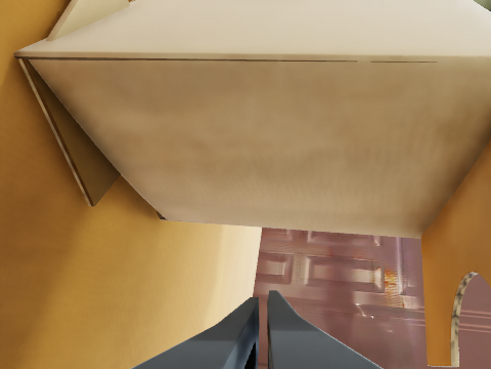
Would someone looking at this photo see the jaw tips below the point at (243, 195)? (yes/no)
Yes.

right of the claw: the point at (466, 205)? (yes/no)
Yes

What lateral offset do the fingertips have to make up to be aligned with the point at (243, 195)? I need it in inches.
Roughly 0.4 in to the left for the point at (243, 195).

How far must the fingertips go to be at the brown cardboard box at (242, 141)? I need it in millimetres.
I estimate 56 mm.

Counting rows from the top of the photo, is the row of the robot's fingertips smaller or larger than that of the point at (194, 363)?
The row number is smaller for the robot's fingertips.

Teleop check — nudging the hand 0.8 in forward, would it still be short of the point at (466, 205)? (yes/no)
No

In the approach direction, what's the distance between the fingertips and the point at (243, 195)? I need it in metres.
Approximately 0.043 m.

